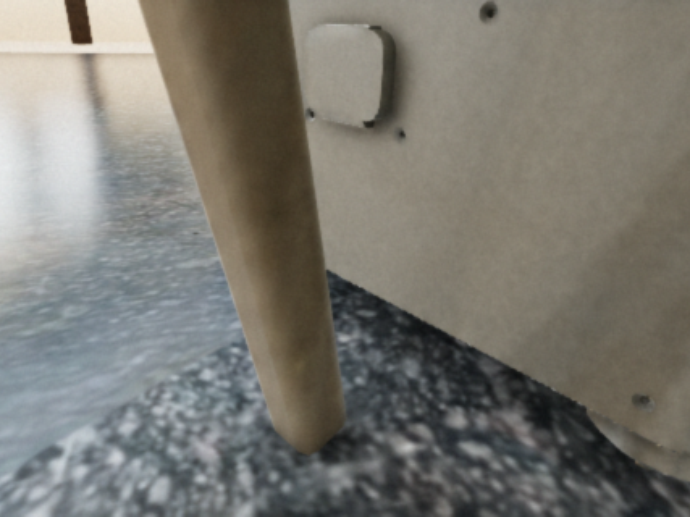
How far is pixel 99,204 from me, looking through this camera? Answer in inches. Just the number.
24.5
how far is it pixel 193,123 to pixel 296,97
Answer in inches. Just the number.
1.4
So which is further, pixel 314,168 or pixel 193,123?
pixel 314,168
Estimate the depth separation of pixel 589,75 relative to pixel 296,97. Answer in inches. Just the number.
1.6
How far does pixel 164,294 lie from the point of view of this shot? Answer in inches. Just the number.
16.8
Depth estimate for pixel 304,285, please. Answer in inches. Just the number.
8.0
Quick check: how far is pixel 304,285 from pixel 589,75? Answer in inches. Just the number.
5.7
